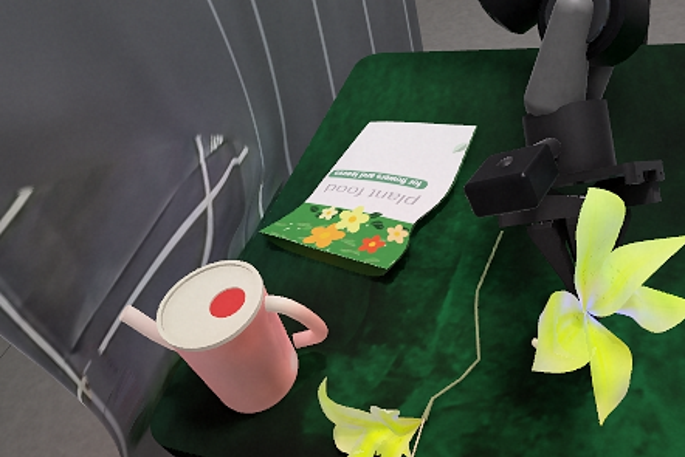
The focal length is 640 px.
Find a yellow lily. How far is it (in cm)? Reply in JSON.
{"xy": [606, 292], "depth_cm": 39.0}
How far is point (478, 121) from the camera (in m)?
0.82
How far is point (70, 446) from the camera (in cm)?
156.0
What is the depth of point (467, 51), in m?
0.93
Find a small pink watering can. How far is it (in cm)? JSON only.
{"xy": [239, 344], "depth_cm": 53.9}
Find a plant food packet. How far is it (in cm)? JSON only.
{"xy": [388, 192], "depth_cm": 74.5}
